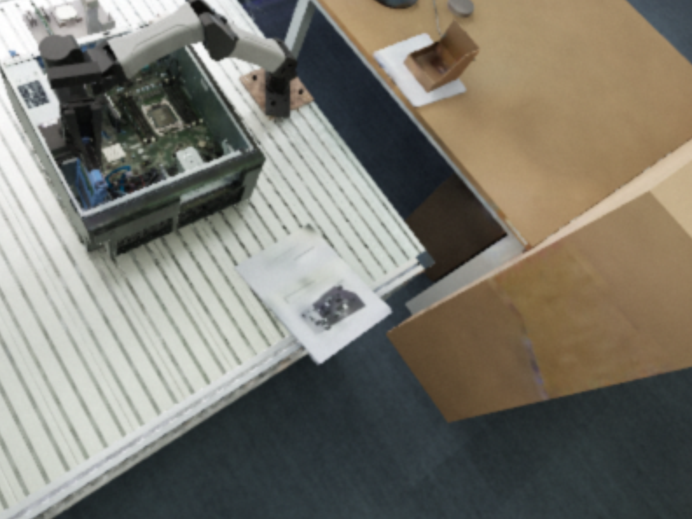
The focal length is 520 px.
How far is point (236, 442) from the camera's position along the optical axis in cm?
183.0

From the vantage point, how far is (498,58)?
193.1 cm

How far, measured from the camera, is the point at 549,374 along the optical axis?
163.2 cm

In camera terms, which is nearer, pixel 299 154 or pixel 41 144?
pixel 41 144

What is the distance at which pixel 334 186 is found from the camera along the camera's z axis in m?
1.391

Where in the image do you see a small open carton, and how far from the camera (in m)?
[455, 51], 1.765 m

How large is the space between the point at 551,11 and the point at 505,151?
2.419 ft

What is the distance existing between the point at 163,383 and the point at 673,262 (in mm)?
1089

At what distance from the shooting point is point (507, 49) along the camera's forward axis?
196.5 cm

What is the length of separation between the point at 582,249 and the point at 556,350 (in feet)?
1.137

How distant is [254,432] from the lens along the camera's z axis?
1.868 meters

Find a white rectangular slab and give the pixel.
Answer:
(415, 93)

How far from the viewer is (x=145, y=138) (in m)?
1.211

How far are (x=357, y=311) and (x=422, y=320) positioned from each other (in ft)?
2.507

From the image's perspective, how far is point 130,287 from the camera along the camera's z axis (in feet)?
3.616

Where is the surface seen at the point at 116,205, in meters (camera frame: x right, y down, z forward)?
(-0.458, -0.107, 0.971)

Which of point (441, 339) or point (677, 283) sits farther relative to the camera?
point (441, 339)

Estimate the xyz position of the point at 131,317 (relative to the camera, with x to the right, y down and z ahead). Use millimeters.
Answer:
(-469, 126, 1067)

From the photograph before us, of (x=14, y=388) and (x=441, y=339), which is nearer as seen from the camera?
(x=14, y=388)
